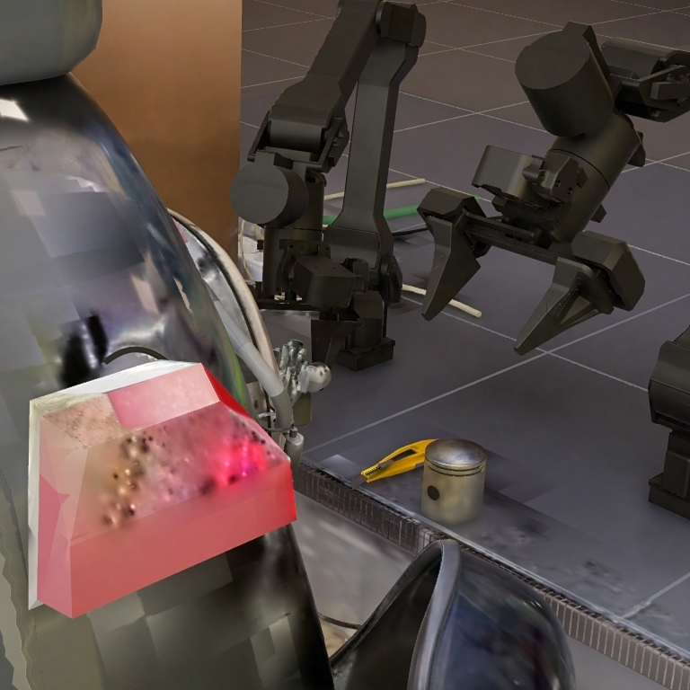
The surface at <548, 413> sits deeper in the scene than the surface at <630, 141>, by 0.5 m.
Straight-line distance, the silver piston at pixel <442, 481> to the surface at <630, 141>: 0.4 m.
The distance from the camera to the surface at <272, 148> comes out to 1.5 m.
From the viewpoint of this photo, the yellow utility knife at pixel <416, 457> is 1.5 m away.
